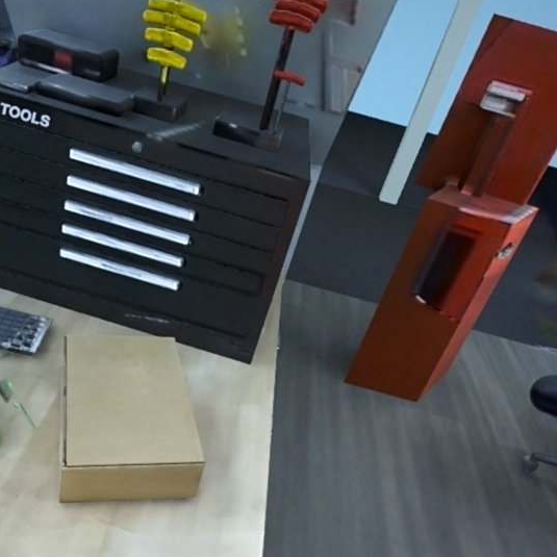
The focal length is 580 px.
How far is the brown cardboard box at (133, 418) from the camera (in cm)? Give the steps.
Actual size ≈ 21.3 cm
Edges: (60, 418), (194, 418)
Size in pixels = 194 - 60 = 134 px
Depth = focal length * actual size / size in pixels = 580 * 21.3 / 134 = 92.2 cm
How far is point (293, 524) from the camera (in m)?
2.062
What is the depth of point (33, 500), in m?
0.870
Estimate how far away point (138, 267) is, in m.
1.198
